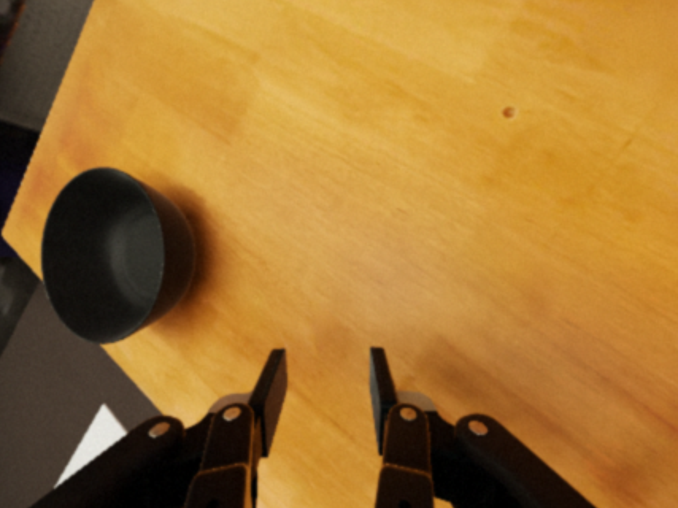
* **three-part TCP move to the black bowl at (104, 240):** 27 cm to the left / 2 cm up / 21 cm forward
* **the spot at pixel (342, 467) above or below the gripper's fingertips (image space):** below
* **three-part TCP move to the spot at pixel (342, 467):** 1 cm to the right / 17 cm down / 10 cm forward
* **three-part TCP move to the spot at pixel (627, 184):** 21 cm to the right / 8 cm up / 9 cm forward
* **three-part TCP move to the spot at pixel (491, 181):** 12 cm to the right / 9 cm up / 12 cm forward
